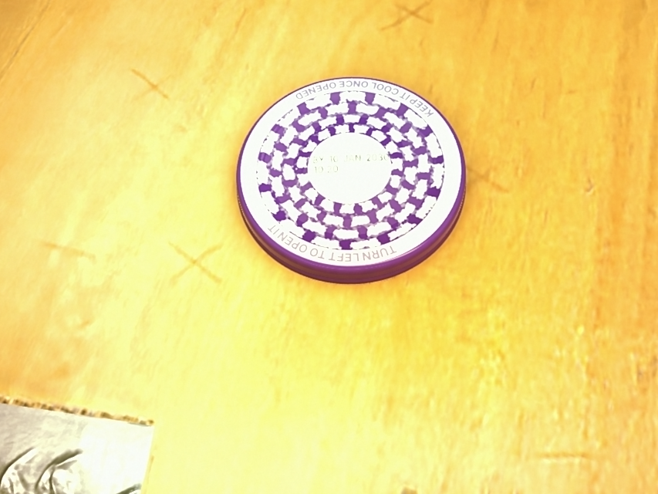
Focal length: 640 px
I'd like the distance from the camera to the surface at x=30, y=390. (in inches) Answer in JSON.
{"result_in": 6.5}
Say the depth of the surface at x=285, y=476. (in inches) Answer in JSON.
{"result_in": 6.1}
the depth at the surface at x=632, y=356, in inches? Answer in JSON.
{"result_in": 6.5}
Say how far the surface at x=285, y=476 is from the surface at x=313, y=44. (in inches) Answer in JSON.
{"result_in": 5.4}
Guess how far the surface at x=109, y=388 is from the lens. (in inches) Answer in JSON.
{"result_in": 6.5}
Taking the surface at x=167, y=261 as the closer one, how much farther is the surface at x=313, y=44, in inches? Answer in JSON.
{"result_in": 1.3}
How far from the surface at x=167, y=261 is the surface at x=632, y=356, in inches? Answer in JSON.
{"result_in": 4.9}
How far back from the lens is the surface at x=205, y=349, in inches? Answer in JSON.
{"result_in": 6.7}
